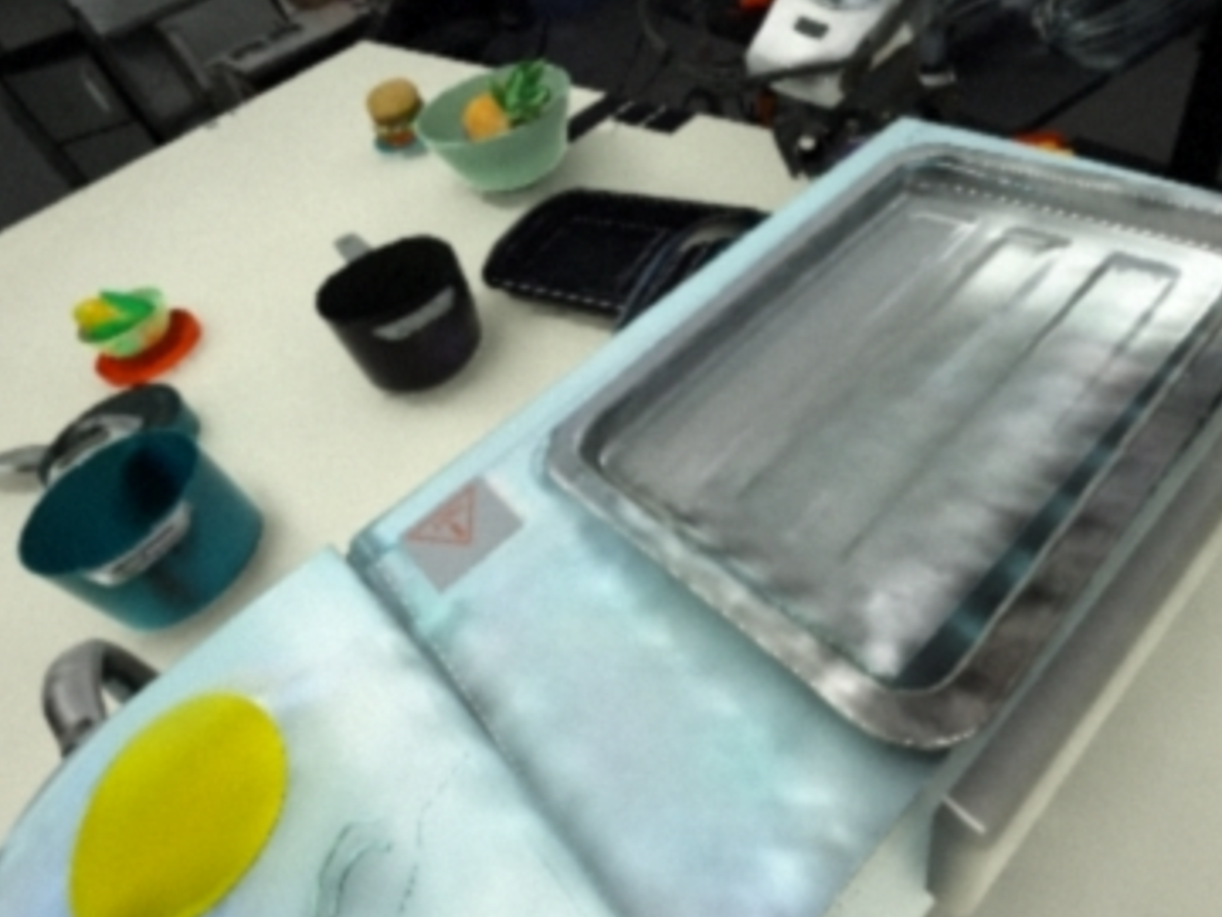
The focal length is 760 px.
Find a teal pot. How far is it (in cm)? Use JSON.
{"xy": [174, 538], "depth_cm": 45.0}
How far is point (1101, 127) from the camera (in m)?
2.013
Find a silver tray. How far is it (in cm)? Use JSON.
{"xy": [775, 497], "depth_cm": 23.6}
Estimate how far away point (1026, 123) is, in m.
0.645
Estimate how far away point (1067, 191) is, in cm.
29.9
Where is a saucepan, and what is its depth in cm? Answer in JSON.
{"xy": [419, 283], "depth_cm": 66.3}
